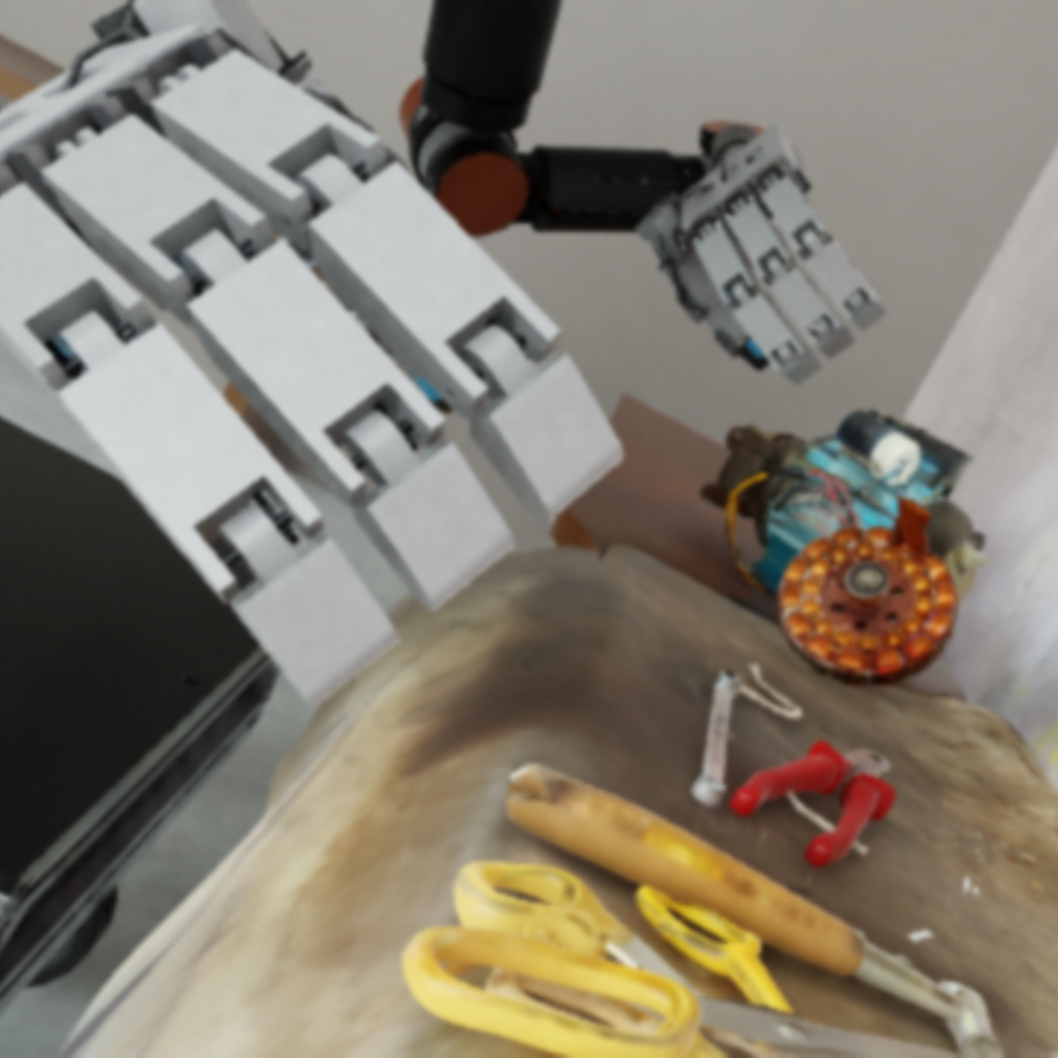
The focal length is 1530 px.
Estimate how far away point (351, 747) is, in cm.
81.4
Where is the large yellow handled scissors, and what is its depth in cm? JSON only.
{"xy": [583, 947], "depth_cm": 54.1}
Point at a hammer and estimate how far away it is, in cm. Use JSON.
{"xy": [551, 806], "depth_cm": 62.4}
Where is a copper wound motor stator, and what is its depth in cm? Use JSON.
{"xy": [818, 601], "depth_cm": 112.5}
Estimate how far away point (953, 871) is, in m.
0.86
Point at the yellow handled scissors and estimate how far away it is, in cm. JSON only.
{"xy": [736, 959], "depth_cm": 59.4}
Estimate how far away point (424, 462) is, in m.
0.34
